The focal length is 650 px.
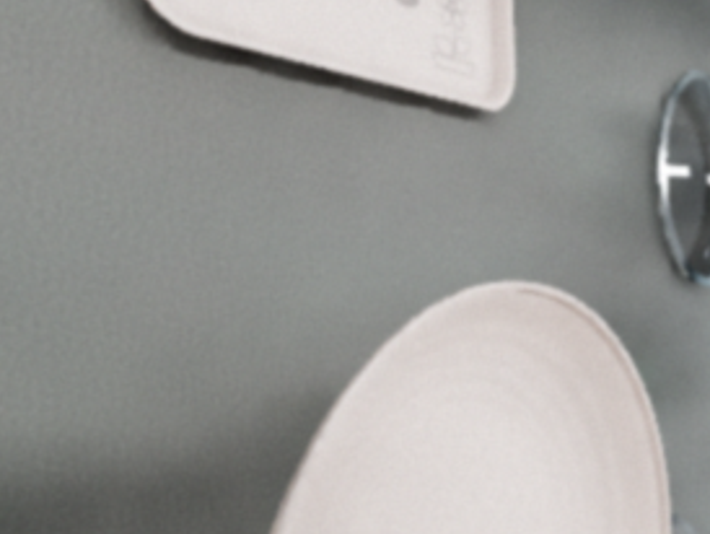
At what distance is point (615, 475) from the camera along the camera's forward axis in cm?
25.9

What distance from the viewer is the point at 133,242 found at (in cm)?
32.9

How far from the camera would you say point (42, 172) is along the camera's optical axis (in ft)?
0.995

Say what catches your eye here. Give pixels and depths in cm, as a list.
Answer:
- clear glass pot lid [708,149]: 73.9 cm

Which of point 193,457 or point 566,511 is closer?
point 566,511

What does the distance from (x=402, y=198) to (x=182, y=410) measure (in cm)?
21.3

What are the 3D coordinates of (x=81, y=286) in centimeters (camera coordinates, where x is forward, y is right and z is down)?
(30.9, -13.1, 1.1)

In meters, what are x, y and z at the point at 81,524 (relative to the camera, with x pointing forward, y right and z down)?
(0.297, -0.132, 0.125)

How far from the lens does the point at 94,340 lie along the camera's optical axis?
0.310 metres

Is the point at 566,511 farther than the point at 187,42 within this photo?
No

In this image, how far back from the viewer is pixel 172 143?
1.142 ft

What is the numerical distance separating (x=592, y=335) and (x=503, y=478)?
2.37 inches

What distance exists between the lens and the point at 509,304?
0.682 ft

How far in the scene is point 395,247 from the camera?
1.482 ft

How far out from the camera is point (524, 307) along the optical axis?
213 millimetres

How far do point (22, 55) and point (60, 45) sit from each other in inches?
0.76
